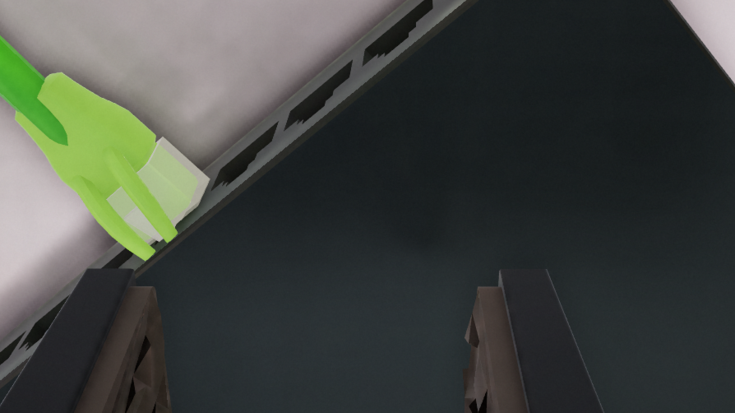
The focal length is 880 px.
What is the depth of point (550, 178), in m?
0.111
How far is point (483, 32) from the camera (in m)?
0.103
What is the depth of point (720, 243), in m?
0.115
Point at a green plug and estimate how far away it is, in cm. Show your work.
Location: (167, 184)
Edge pixels: (37, 96), (177, 222)
Apparent size = √((177 - 37)² + (222 - 96)²) = 188 px
True size ≈ 2.5 cm
Depth = focal length · true size / apparent size = 880 · 2.5 / 188 = 11.7 cm
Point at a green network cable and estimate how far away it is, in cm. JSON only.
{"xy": [10, 71], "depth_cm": 11.3}
